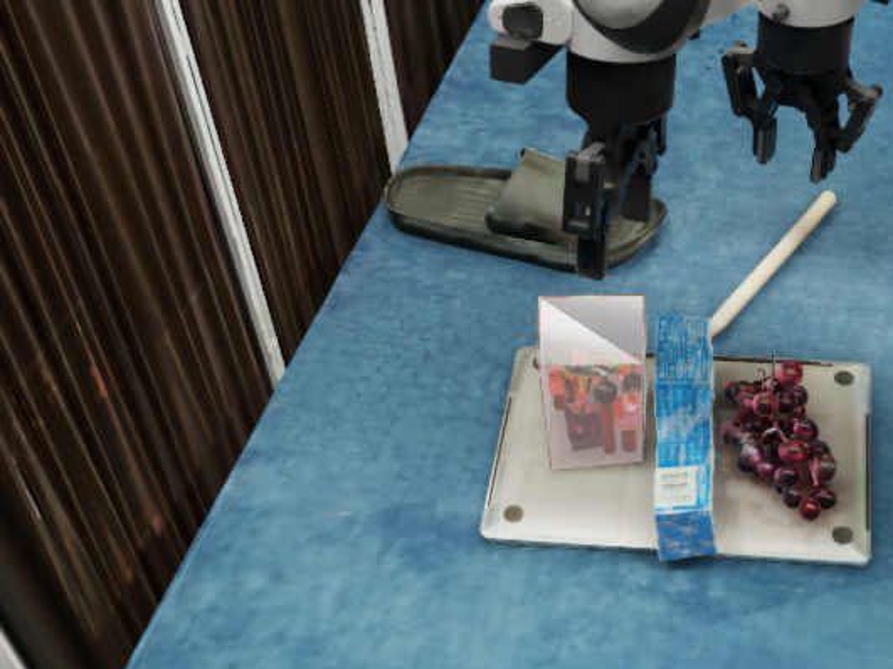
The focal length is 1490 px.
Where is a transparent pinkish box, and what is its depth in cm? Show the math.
Location: (591, 385)
Edge pixels: (591, 295), (591, 466)
Span in pixels = 466 - 295 = 171 px
Real span: about 13.7 cm
Distance = focal length * real span / span in pixels = 1490 * 13.7 / 171 = 119.4 cm
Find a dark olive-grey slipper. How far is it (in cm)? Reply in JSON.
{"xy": [421, 197], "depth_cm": 143.7}
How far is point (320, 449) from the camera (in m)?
1.247
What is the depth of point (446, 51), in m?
1.987
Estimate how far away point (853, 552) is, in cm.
112.0
